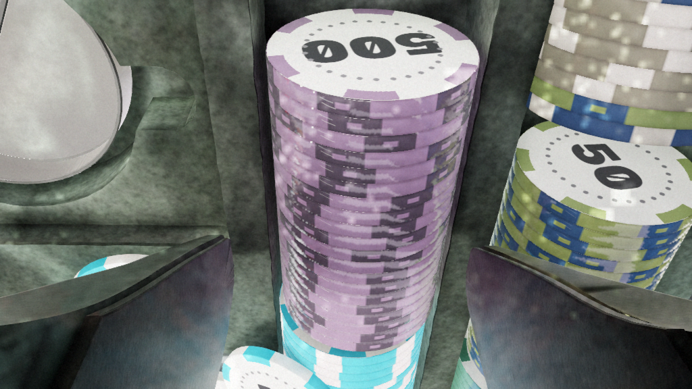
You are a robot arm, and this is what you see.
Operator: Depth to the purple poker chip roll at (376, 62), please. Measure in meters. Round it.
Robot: The depth is 0.10 meters.
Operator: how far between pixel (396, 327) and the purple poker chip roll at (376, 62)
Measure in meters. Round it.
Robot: 0.06 meters
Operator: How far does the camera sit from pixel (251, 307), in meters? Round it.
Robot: Around 0.14 meters.
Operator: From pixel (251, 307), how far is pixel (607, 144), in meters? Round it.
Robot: I get 0.10 meters.
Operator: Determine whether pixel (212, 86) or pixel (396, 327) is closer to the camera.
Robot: Closer: pixel (212, 86)
